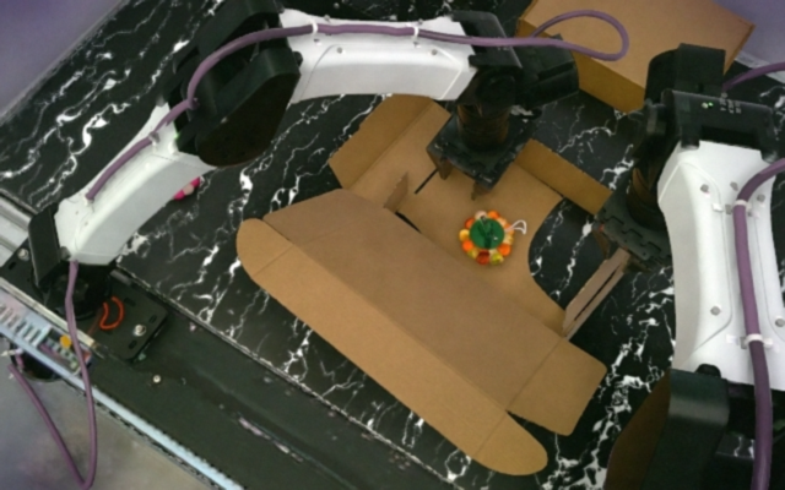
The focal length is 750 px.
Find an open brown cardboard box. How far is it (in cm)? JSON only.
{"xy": [314, 260], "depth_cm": 72.3}
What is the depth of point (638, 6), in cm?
100.6
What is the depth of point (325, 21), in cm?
61.8
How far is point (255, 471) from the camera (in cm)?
81.0
